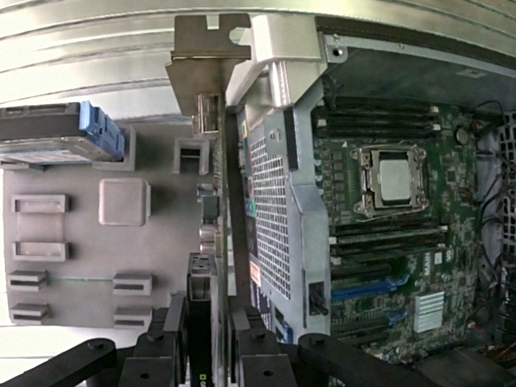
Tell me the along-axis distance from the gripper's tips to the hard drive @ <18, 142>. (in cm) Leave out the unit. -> 6.3
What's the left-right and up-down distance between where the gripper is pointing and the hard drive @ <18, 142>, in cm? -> left by 11.4 and up by 8.4
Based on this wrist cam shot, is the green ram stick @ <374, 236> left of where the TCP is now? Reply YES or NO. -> NO
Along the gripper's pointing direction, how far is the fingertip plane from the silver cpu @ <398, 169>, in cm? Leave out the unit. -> 21.0
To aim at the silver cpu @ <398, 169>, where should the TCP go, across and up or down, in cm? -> right by 20.5 and up by 6.8
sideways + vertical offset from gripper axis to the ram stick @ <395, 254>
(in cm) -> right by 19.1 and down by 1.7
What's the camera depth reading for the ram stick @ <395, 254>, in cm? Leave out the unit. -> 33.2
